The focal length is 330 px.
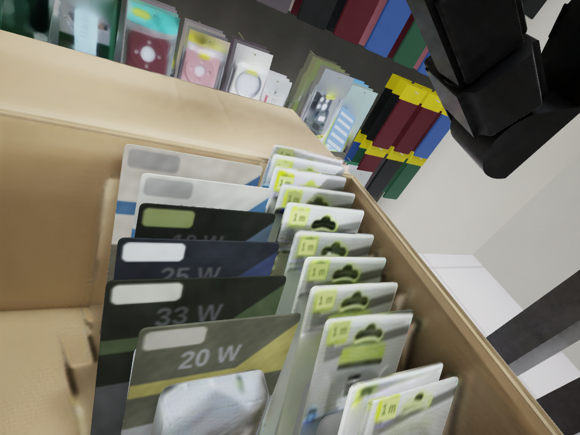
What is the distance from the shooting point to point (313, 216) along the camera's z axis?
258 millimetres

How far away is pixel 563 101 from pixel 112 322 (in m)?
0.514

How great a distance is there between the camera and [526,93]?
1.171 ft

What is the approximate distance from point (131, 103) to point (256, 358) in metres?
0.218

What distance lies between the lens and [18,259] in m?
0.260

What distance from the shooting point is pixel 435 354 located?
0.229m

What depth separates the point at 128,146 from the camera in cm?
22.9

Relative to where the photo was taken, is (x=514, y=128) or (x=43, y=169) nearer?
(x=43, y=169)

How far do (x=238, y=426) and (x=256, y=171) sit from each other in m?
0.184

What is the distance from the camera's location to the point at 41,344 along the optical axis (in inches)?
11.00

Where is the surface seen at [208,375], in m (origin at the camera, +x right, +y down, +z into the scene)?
(-0.050, 0.097, 0.202)

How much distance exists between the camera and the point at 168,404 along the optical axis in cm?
18.0

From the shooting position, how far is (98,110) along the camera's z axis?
23.6 cm

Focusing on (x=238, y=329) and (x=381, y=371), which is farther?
(x=381, y=371)

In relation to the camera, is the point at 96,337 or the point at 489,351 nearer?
the point at 489,351

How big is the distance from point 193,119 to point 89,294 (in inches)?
7.52

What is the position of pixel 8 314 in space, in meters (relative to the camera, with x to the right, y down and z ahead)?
(-0.244, 0.084, 0.286)
